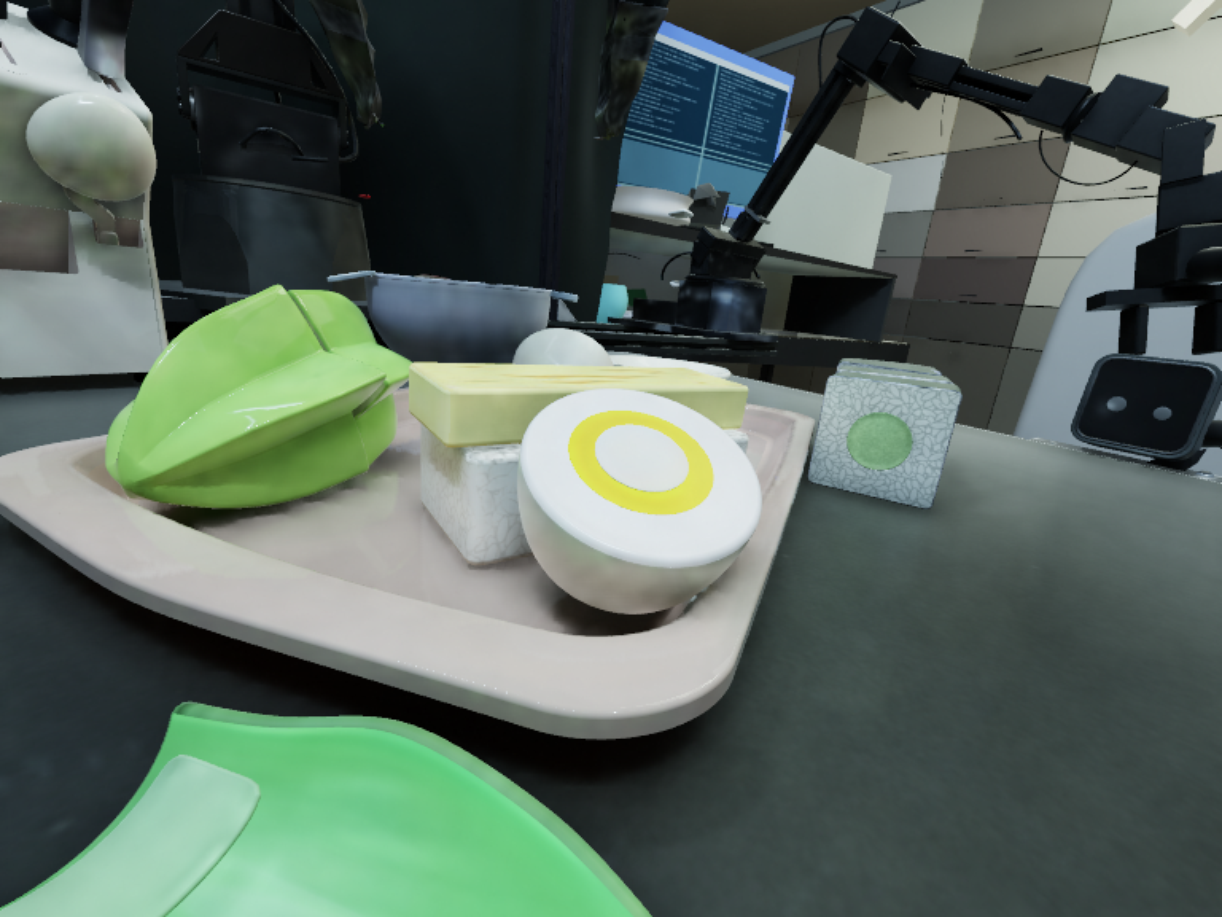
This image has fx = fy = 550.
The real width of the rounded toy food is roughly 37 mm.
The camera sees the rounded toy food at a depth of 78 mm.
